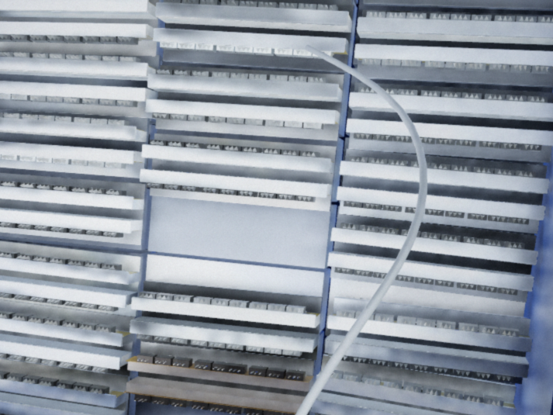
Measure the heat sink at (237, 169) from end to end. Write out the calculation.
Physical size: about 11.2 cm
Edge pixels: (152, 162), (334, 179)
Apparent size = sqrt((334 - 152)^2 + (179 - 162)^2) = 183 px
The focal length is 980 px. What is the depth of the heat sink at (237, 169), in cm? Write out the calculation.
Depth = focal length * physical size / apparent size = 980 * 11.2 / 183 = 60.0 cm
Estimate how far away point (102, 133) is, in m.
0.59
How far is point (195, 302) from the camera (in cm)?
58.6
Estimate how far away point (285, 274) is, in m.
0.60
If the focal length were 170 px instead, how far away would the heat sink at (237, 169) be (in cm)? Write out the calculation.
Depth = focal length * physical size / apparent size = 170 * 11.2 / 183 = 10.4 cm
